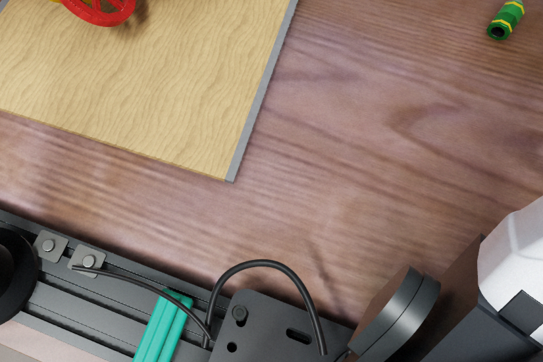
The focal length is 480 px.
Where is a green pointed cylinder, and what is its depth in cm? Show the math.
Pixel: (499, 29)
Endpoints: (493, 38), (520, 0)
Span in pixels = sqrt((520 - 493)^2 + (38 - 0)^2) = 47 px
True span ≈ 4.3 cm
Distance = focal length * true span / span in pixels = 480 * 4.3 / 47 = 43.9 cm
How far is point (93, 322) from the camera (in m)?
0.30
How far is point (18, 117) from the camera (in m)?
0.39
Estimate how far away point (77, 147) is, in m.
0.38
